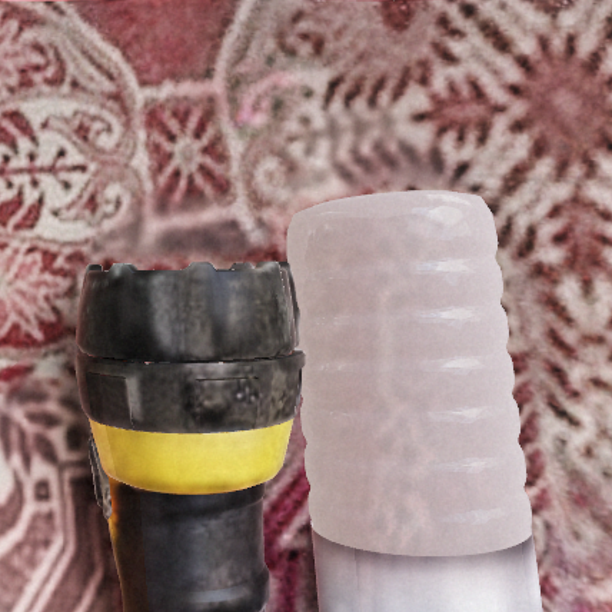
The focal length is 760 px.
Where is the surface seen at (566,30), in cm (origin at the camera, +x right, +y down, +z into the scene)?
(8.1, -9.0, 25.7)

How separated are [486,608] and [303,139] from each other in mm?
150

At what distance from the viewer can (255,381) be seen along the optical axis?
0.20 metres

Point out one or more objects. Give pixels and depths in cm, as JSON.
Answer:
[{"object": "plastic bottle", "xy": [369, 425], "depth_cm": 21.8}]

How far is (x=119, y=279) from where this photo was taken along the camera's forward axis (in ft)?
0.66

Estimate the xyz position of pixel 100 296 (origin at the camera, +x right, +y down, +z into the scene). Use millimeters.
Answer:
(-57, -3, 205)

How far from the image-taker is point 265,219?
26.2cm

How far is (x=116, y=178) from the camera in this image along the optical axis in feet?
0.80

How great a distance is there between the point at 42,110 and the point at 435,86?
0.13m

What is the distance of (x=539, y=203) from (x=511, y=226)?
1.1 cm

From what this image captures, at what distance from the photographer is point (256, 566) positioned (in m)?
0.23

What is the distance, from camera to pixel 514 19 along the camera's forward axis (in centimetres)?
25.9

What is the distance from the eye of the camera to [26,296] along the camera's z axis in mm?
235

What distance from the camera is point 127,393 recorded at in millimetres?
201
